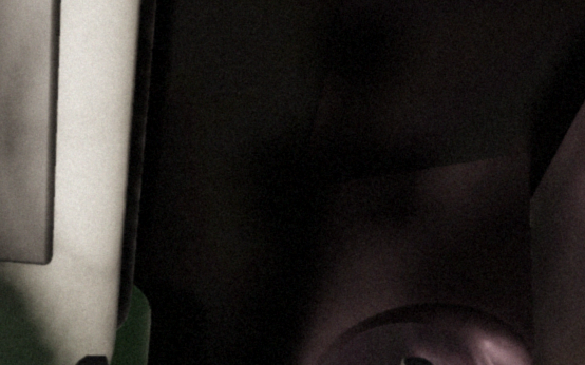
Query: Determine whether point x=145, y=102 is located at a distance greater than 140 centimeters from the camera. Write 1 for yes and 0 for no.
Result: 0
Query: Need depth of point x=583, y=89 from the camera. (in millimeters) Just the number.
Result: 785
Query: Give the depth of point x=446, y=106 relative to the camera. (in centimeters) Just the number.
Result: 78.6
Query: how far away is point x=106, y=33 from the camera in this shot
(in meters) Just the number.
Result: 0.542
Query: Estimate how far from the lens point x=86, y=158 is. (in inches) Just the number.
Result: 22.7
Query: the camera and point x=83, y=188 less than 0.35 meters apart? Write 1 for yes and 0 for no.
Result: 0
